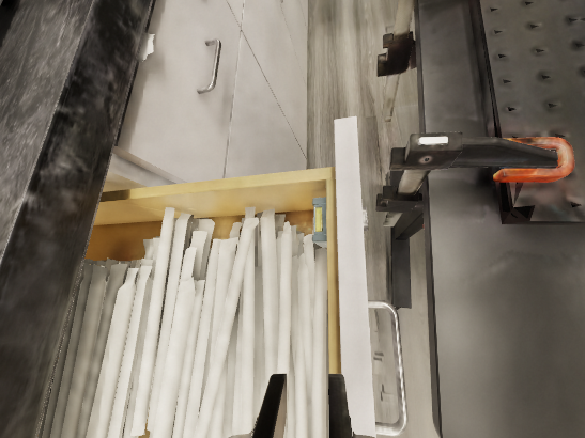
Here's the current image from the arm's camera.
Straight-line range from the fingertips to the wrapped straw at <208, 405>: 16.0 centimeters.
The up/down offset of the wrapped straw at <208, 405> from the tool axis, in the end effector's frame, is 8.6 centimeters down.
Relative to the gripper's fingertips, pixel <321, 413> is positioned 0.6 centimeters to the right, 8.6 centimeters down and 8.4 centimeters forward.
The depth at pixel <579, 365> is 12.2 centimeters.
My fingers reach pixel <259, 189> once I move 5.4 centimeters to the left, 11.7 centimeters up and 9.7 centimeters forward.
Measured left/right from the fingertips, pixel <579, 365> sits 16.4 centimeters to the right.
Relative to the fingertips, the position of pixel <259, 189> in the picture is higher.
